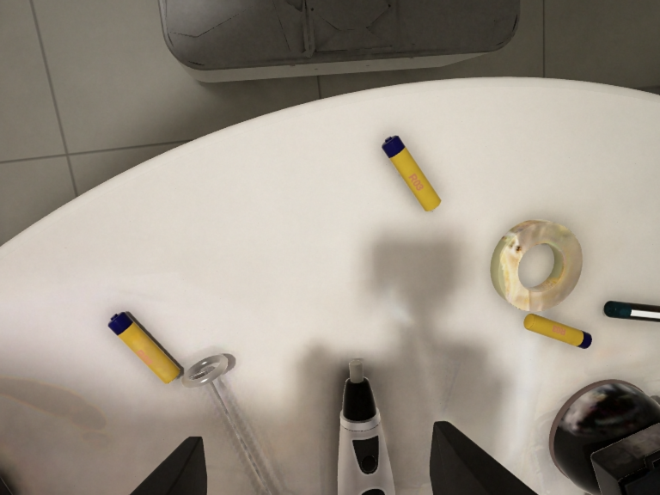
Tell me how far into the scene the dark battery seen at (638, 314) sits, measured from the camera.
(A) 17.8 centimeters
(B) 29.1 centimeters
(B) 29.1 centimeters
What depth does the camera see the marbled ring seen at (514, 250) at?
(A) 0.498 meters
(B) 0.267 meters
(B) 0.267 meters
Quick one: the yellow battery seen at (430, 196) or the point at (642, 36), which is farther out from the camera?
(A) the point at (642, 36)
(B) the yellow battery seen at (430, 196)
(A) the point at (642, 36)
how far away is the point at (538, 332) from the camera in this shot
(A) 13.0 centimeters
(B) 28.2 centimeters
(B) 28.2 centimeters
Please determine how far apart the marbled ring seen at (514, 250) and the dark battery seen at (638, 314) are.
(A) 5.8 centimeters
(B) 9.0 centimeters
(B) 9.0 centimeters
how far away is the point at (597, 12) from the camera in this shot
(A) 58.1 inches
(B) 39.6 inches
(B) 39.6 inches
